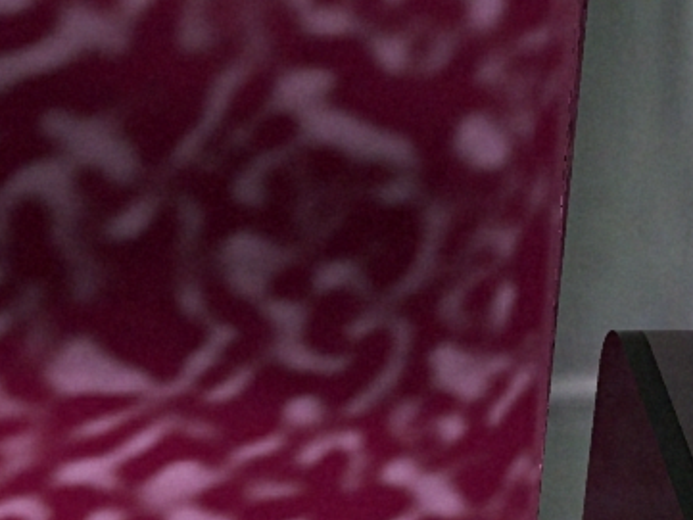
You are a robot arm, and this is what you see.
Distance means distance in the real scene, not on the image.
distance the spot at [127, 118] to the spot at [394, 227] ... 2.0 centimeters
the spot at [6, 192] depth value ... 12.3 centimeters
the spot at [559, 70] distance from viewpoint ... 12.0 centimeters
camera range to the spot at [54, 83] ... 11.9 centimeters
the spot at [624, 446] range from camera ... 10.4 centimeters
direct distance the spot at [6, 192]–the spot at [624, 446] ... 4.7 centimeters
